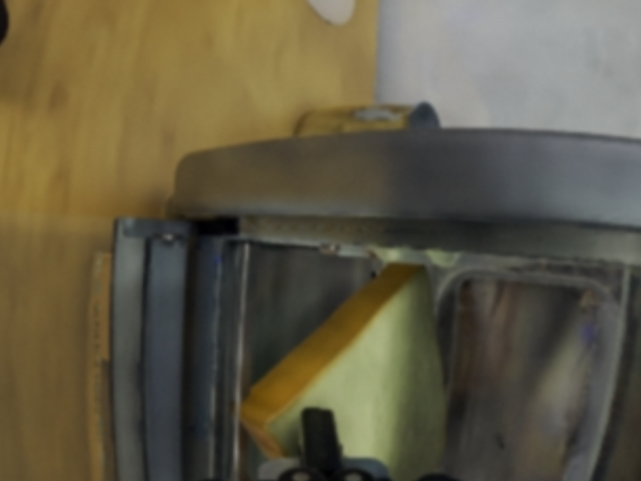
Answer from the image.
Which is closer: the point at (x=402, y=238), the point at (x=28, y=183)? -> The point at (x=402, y=238).
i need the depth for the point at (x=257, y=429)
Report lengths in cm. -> 12.0 cm.
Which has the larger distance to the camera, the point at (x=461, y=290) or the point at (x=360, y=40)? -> The point at (x=360, y=40).
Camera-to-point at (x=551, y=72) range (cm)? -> 33.6 cm.
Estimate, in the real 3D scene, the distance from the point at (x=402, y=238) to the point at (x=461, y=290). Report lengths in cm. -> 22.9 cm.
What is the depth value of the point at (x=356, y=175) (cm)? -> 9.5 cm.
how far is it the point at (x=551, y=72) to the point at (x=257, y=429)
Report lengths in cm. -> 38.7 cm.
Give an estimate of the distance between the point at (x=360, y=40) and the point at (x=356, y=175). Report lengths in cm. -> 31.4 cm.
